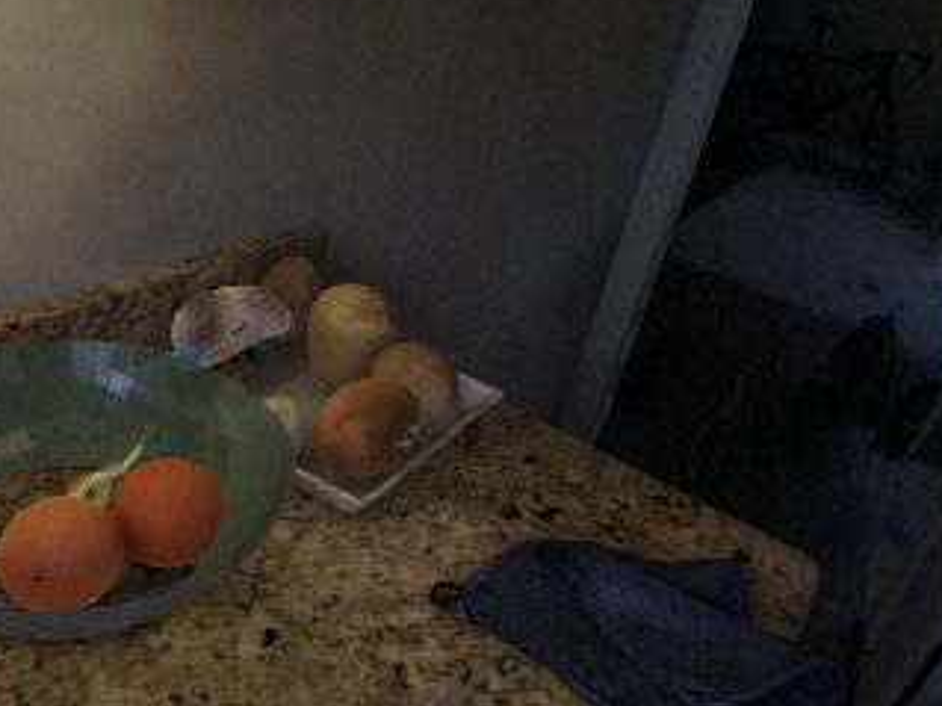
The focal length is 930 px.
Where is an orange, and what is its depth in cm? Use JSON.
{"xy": [160, 497], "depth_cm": 62.2}
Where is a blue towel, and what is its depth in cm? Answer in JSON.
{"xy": [760, 674], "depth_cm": 70.4}
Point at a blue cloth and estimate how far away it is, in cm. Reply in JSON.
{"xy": [541, 612], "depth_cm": 73.5}
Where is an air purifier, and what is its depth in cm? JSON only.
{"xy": [931, 648], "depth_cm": 176.8}
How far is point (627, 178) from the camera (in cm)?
210.4
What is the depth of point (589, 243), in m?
2.06
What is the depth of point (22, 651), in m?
0.60
